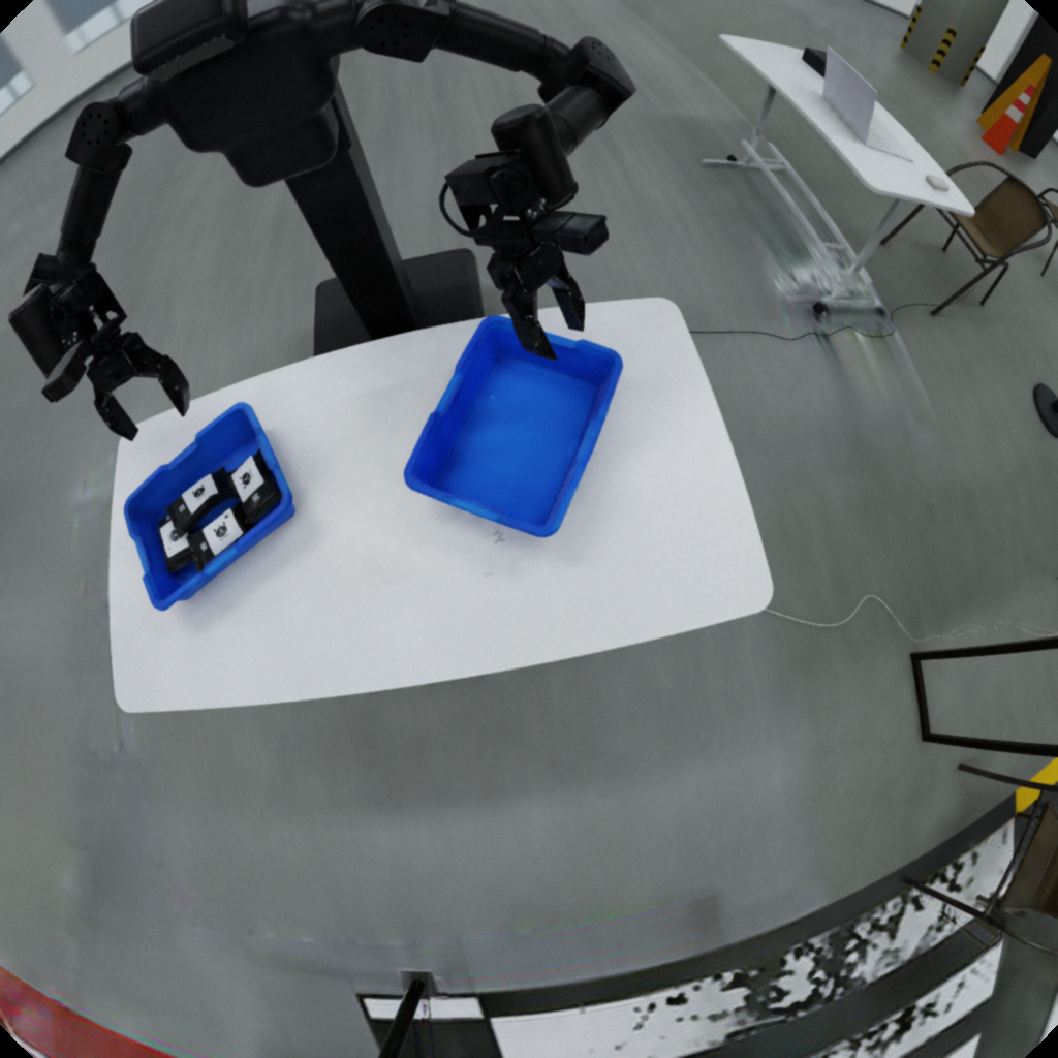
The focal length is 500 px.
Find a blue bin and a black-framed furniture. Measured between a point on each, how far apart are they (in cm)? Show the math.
Blue bin: pixel (514, 438), depth ≈ 78.1 cm
Black-framed furniture: pixel (1016, 749), depth ≈ 83.6 cm
Offset in the image plane ≈ 161.3 cm
Depth offset = 83.6 - 78.1 = 5.5 cm
Straight-line distance = √(offset in the image plane² + depth offset²) = √(161.3² + 5.5²) = 161.4 cm
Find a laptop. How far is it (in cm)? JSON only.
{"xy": [854, 94], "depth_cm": 95.3}
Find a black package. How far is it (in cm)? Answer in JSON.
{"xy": [261, 486], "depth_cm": 73.5}
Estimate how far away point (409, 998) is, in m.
1.021
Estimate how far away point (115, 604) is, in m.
0.730
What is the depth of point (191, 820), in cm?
128.9
